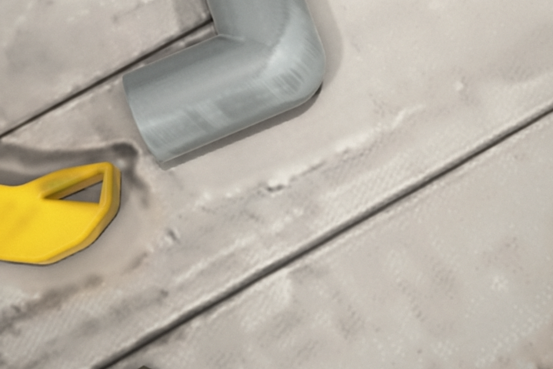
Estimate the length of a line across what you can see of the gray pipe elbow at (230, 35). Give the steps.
Actual span ≈ 5.9 cm
Edge pixels: (122, 81), (306, 3)
Span in the image = sqrt((306 - 122)^2 + (81 - 3)^2) = 200 px
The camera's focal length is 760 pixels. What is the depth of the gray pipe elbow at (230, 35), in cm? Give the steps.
Depth = focal length * actual span / span in the image = 760 * 5.9 / 200 = 22.4 cm
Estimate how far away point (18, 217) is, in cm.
22.2
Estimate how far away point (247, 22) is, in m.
0.221
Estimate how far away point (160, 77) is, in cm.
21.9
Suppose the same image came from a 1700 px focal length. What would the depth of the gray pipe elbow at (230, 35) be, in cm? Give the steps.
Depth = focal length * actual span / span in the image = 1700 * 5.9 / 200 = 50.1 cm
